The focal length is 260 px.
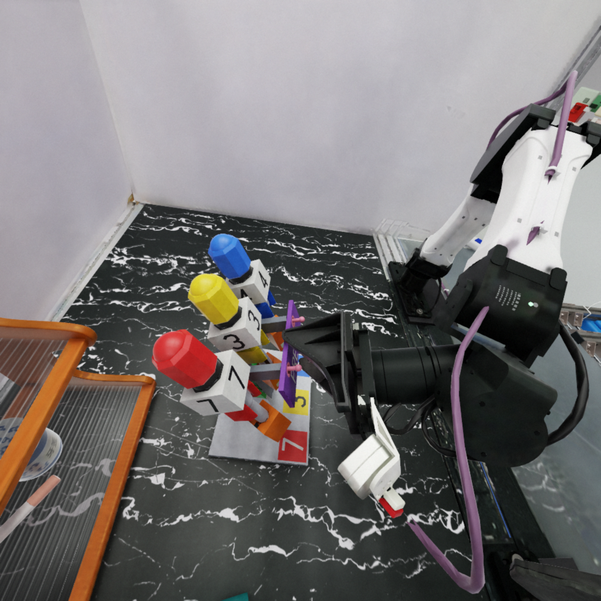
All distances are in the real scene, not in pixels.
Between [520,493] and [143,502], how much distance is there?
580mm

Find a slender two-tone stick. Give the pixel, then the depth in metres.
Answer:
(12, 519), 0.295 metres

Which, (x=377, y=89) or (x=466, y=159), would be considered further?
(x=466, y=159)

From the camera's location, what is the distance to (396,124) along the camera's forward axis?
0.645 m

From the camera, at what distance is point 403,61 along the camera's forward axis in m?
0.552

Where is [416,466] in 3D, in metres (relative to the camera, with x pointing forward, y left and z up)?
(0.436, -0.191, -0.273)

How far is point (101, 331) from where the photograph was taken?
496 mm

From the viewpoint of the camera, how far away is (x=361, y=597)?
0.327 m

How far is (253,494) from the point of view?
375 mm

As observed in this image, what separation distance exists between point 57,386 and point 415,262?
0.636 meters

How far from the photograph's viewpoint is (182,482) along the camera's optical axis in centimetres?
37.0

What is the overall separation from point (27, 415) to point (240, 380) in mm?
210

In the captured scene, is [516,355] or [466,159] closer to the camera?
[516,355]

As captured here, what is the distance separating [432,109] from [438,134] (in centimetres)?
6.6

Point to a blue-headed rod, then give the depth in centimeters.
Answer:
(226, 247), 29.7 centimeters

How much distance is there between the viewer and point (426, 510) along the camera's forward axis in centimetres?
39.7

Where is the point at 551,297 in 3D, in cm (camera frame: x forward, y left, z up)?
(22.7, -21.5, 0.2)

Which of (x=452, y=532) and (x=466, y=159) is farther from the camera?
(x=466, y=159)

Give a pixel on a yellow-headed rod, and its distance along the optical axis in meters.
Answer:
(221,309), 0.263 meters

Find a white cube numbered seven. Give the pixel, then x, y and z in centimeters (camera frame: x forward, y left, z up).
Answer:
[206, 404], at (24.4, 8.7, -9.6)

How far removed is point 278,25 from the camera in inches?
19.99

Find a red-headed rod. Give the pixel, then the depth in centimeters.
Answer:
[182, 353], 20.7 centimeters
